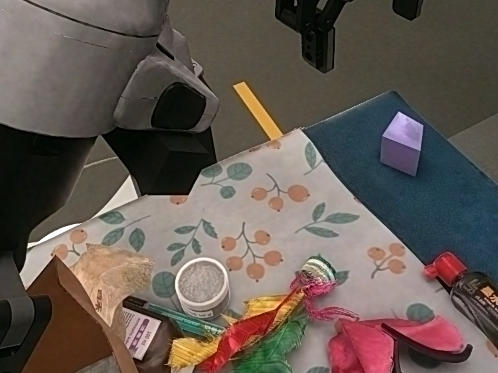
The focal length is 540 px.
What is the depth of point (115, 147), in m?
0.27
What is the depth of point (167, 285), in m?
0.64
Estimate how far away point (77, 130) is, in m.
0.21
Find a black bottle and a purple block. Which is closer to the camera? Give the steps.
Black bottle: at (473, 295), depth ≈ 56.0 cm
Purple block: at (398, 155), depth ≈ 71.2 cm
Comparison: 56.0 < 71.2
Answer: black bottle
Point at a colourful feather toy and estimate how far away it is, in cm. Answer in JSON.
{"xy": [220, 349], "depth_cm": 47.7}
